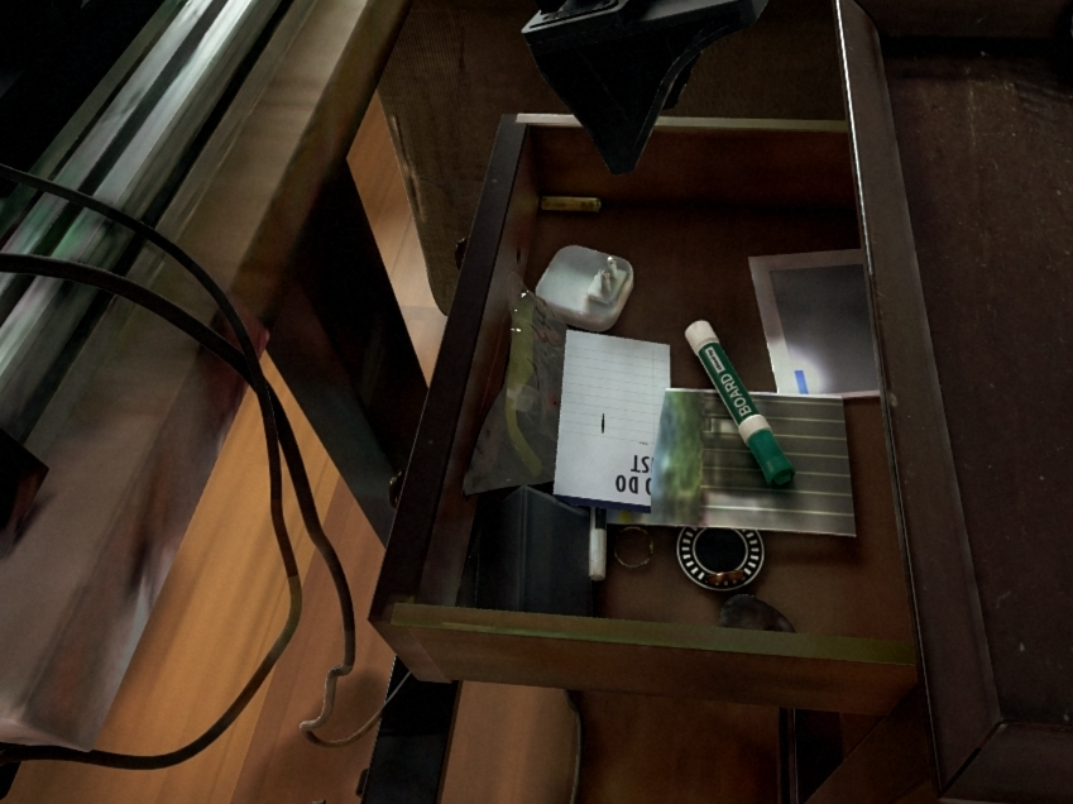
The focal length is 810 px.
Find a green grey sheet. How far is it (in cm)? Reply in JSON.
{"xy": [686, 464], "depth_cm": 48.7}
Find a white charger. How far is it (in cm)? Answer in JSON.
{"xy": [575, 271], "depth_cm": 56.6}
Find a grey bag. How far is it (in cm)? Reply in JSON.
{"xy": [504, 440], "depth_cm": 47.0}
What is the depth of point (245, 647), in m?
1.012
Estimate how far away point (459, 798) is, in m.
0.905
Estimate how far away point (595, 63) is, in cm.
34.5
